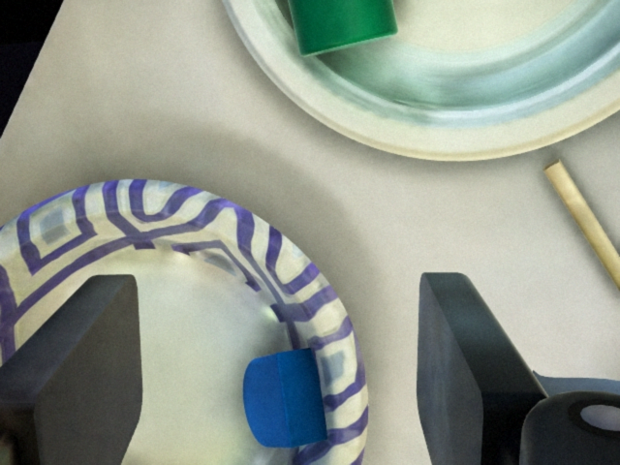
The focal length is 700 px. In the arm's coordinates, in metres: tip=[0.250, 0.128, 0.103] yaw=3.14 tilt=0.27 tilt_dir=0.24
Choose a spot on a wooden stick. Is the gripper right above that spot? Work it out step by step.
Wooden stick: pixel (582, 209)
Going straight down, the gripper lands at: (407, 152)
Offset right in the image ≈ 0.055 m
Offset up in the image ≈ -0.015 m
Image right, in the arm's axes = (cos(yaw), sin(yaw)) = (cos(3.14), sin(3.14)) = (-1.000, 0.002)
Image up, in the arm's axes = (-sin(yaw), cos(yaw)) = (-0.002, -1.000)
Move = offset right * image right + offset up * image up = 0.055 * (-1.000, 0.002) + (-0.015) * (-0.002, -1.000) = (-0.055, 0.015) m
New position = tip + move = (0.250, 0.128) + (-0.055, 0.015) = (0.195, 0.143) m
Distance to move = sqrt((-0.055)^2 + 0.015^2) = 0.057 m
Lined up (within 0.02 m)? 0.057 >= 0.02, so no
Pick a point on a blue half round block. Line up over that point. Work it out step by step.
Blue half round block: pixel (277, 410)
Going straight down, the gripper lands at: (407, 152)
Offset right in the image ≈ -0.035 m
Offset up in the image ≈ -0.081 m
Image right, in the arm's axes = (cos(yaw), sin(yaw)) = (cos(3.14), sin(3.14)) = (-1.000, 0.002)
Image up, in the arm's axes = (-sin(yaw), cos(yaw)) = (-0.002, -1.000)
Move = offset right * image right + offset up * image up = -0.035 * (-1.000, 0.002) + (-0.081) * (-0.002, -1.000) = (0.035, 0.081) m
New position = tip + move = (0.250, 0.128) + (0.035, 0.081) = (0.285, 0.209) m
Distance to move = sqrt(0.035^2 + 0.081^2) = 0.088 m
Lined up to begin with (within 0.02 m)? 0.088 >= 0.02, so no
